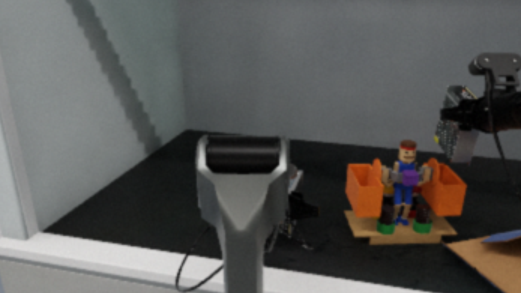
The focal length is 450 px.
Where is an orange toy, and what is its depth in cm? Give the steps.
Location: (443, 202)
Endpoints: (421, 195), (445, 164)
Apparent size = √((445 − 421)² + (195 − 164)²) = 39 px
Real size ≈ 8.7 cm
Distance = focal length × real size ÷ apparent size = 450 × 8.7 ÷ 39 = 100.4 cm
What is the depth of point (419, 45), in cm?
134.7
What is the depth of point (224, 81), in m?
1.53
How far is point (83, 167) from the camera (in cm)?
108.4
